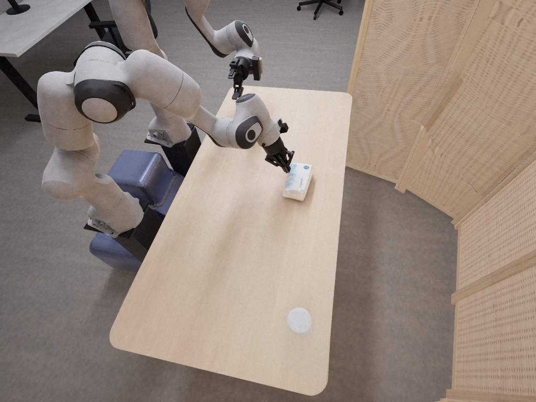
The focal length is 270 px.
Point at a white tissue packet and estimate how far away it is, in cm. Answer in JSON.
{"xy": [296, 182], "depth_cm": 107.5}
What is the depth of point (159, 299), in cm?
92.1
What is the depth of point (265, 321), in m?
0.863
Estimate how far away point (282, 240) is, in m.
1.017
